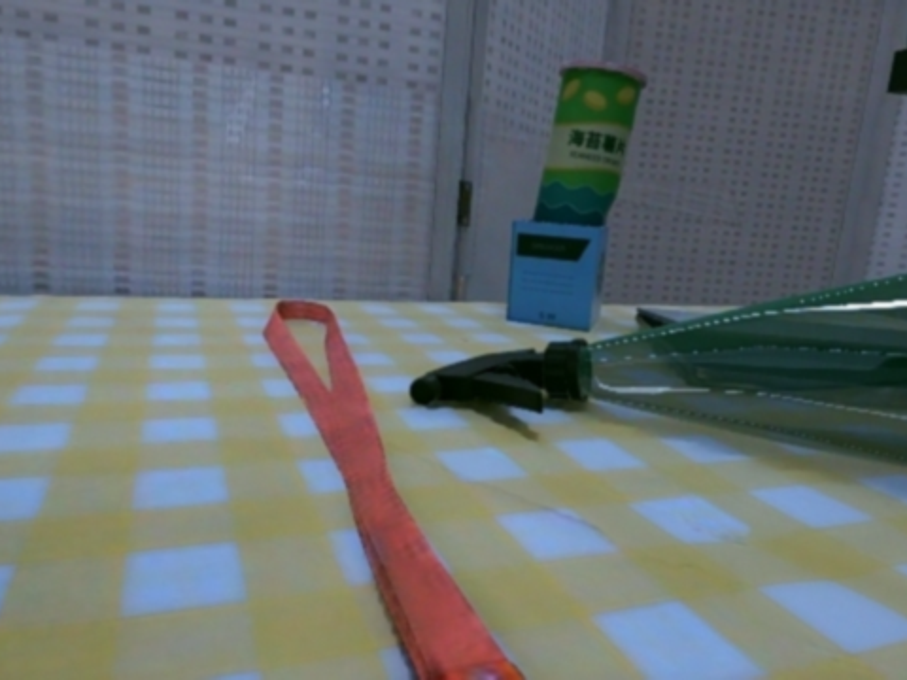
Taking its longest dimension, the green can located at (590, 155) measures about 12 cm.
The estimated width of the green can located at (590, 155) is 6 cm.
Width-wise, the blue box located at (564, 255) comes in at 8 cm.
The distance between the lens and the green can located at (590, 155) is 55 cm.
